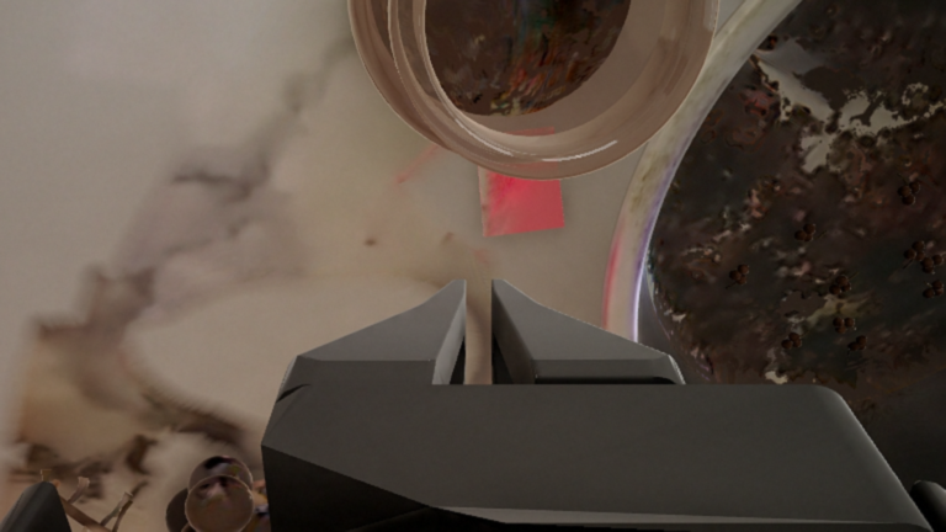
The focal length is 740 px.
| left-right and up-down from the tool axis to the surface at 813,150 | Right by 13.3 centimetres, down by 1.0 centimetres |
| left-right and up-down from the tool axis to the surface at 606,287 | Right by 4.1 centimetres, down by 2.8 centimetres |
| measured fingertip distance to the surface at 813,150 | 18.8 centimetres |
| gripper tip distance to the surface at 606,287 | 7.4 centimetres |
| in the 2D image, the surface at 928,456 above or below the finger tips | Below |
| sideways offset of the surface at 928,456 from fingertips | Right by 20.3 centimetres |
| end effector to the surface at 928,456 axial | 10.6 centimetres |
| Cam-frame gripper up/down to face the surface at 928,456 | Down |
